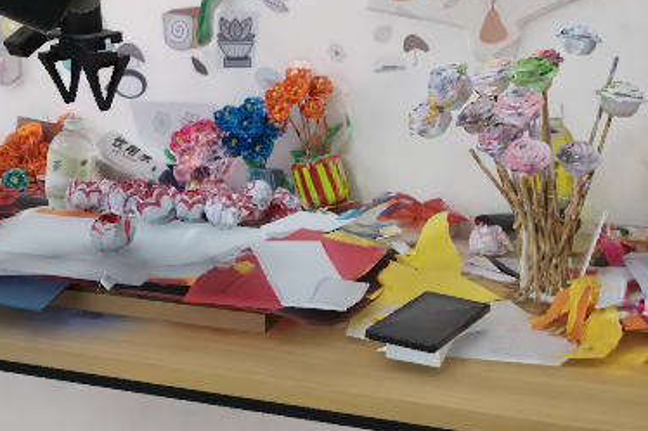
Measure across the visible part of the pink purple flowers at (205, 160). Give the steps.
Real size ≈ 8.8 cm
Endpoints: (175, 157), (235, 164)
Apparent size = √((235 - 175)² + (164 - 157)²) = 60 px
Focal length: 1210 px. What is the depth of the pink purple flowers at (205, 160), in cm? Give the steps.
Depth = focal length × real size / apparent size = 1210 × 8.8 / 60 = 177.5 cm
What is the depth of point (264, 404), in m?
1.301
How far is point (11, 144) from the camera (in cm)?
189.2
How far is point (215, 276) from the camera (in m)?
1.393
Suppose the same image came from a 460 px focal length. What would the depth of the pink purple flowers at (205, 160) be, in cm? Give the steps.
Depth = focal length × real size / apparent size = 460 × 8.8 / 60 = 67.5 cm
